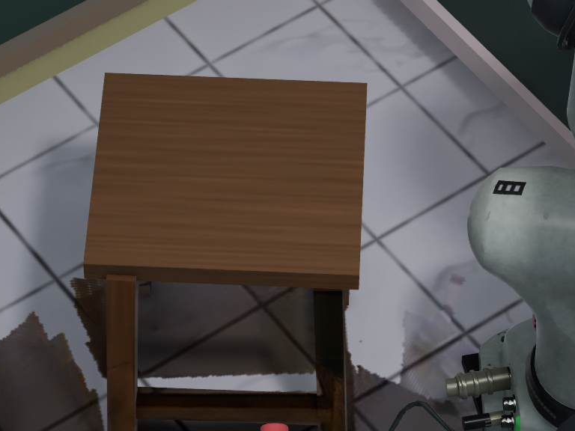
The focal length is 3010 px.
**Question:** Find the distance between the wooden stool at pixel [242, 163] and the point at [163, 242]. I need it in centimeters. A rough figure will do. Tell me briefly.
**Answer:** Approximately 12 centimeters.

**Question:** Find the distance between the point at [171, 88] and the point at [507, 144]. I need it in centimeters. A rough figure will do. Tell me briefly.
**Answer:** Approximately 49 centimeters.

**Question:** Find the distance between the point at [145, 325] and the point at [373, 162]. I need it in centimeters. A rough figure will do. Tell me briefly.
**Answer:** Approximately 32 centimeters.

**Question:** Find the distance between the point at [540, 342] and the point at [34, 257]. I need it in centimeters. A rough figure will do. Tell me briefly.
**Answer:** Approximately 60 centimeters.

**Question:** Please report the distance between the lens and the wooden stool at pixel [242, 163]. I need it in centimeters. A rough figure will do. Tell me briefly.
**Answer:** About 279 centimeters from the camera.

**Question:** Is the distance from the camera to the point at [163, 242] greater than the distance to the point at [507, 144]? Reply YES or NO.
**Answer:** NO

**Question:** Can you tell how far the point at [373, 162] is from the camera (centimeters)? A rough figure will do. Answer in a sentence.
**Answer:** It's 318 centimeters away.

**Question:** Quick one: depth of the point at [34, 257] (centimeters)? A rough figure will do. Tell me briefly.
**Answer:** Roughly 310 centimeters from the viewpoint.

